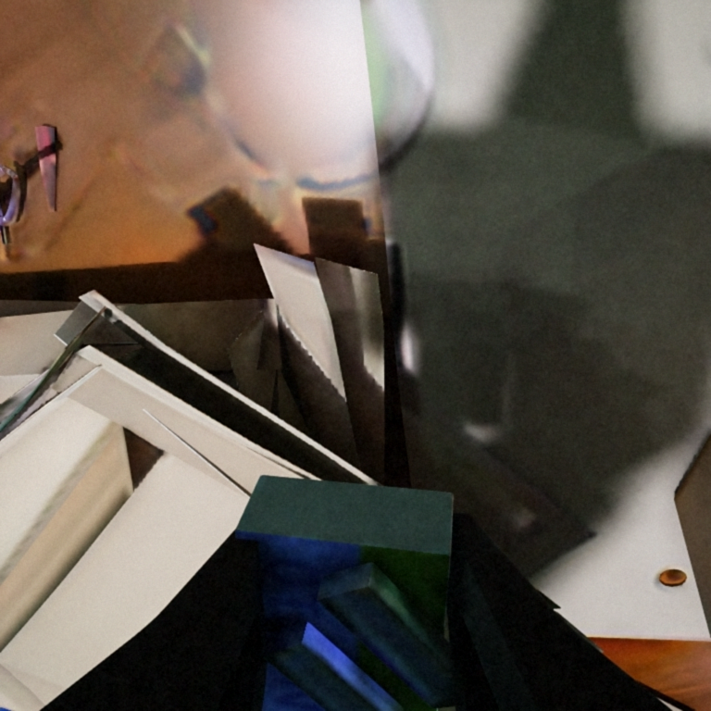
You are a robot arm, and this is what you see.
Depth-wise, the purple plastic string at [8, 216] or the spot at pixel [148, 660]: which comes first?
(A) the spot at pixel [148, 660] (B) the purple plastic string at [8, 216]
(A)
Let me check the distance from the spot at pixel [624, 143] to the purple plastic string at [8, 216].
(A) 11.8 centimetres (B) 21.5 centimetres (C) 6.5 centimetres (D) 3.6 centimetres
(B)
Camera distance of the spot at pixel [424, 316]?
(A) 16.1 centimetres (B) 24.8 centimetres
(B)
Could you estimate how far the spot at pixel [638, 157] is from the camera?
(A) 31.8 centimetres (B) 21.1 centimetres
(B)
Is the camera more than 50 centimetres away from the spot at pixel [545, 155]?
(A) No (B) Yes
(A)
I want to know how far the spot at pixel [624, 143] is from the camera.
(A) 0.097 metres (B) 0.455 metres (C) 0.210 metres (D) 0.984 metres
(C)
